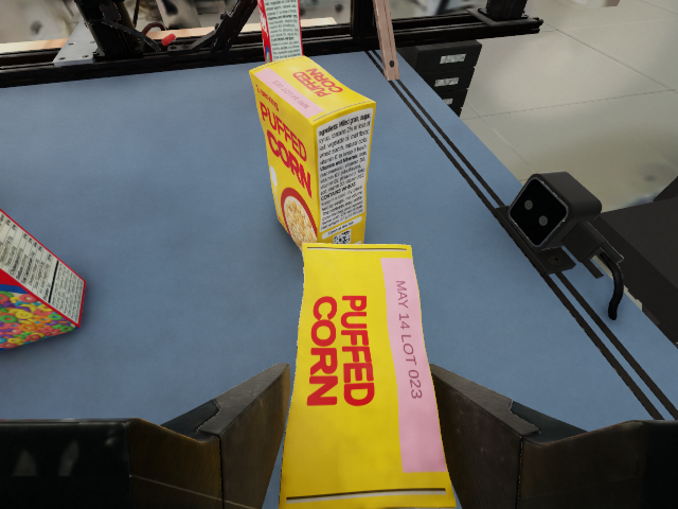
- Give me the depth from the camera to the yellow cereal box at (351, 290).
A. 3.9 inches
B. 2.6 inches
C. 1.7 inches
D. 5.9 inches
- A.
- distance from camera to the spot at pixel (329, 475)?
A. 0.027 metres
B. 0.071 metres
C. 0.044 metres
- B.
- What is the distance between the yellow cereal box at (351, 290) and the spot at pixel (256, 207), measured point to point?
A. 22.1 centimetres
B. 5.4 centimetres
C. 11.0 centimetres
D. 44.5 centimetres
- A.
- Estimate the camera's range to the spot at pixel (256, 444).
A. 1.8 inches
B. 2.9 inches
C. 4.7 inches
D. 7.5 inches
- B.
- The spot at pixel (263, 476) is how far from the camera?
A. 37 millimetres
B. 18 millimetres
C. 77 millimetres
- C.
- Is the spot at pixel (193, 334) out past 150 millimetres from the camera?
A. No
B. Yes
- B.
